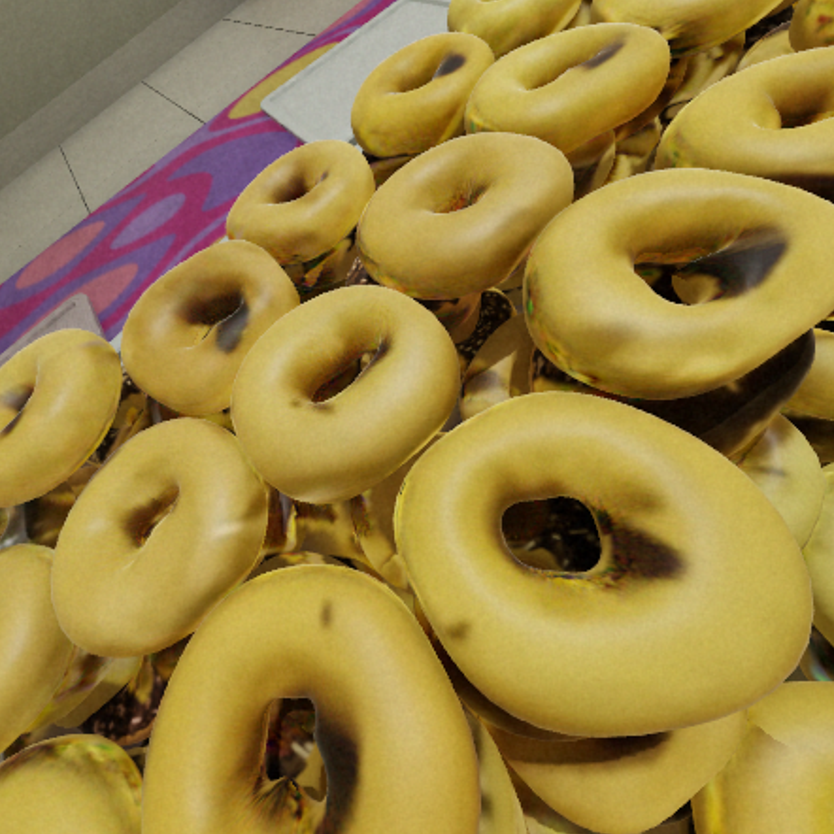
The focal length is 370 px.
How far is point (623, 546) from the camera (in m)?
0.079
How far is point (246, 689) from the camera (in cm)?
8.9
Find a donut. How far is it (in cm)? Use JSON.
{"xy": [704, 646], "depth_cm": 6.3}
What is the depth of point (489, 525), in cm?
9.2
